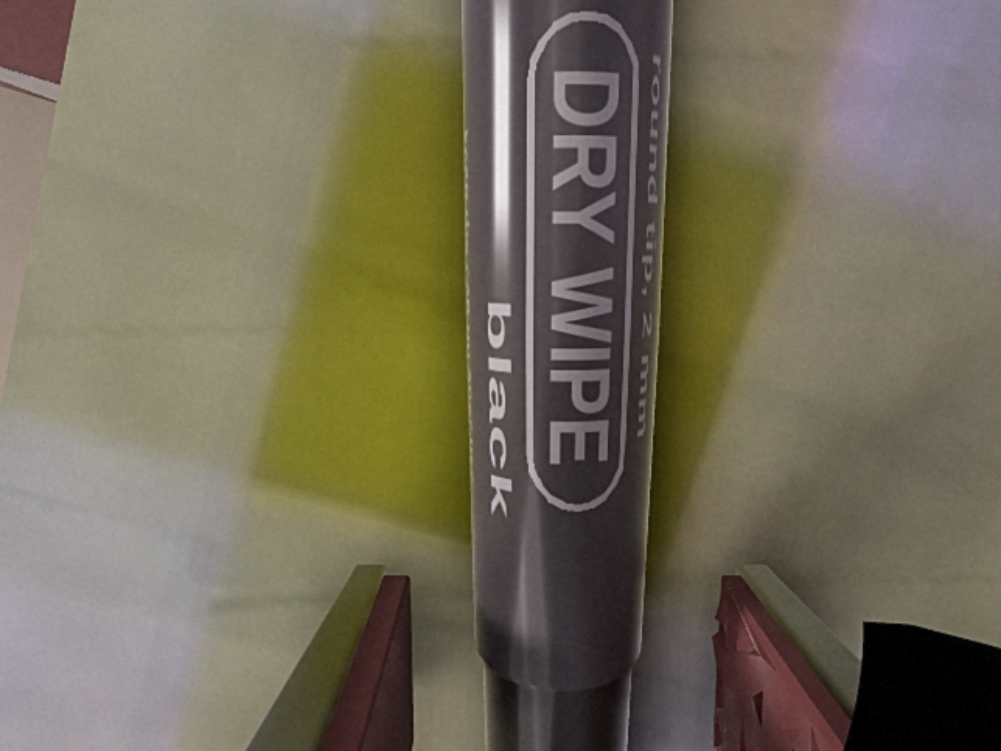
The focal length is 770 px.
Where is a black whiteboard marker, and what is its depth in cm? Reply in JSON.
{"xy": [586, 439], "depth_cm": 7.3}
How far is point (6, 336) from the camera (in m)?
0.788
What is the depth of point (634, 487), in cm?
7.7
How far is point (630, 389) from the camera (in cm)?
7.4
